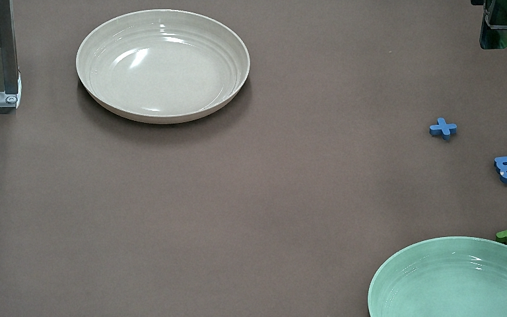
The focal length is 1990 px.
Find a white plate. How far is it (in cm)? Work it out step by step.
Pixel: (136, 53)
Edge pixels: (76, 66), (250, 66)
Size in the image = 250 - 76 = 174 px
True size ≈ 19.9 cm
Depth = focal length · true size / size in the image = 1990 · 19.9 / 174 = 227.6 cm
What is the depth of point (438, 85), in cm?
229.5
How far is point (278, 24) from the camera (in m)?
2.376
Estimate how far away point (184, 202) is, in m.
2.133
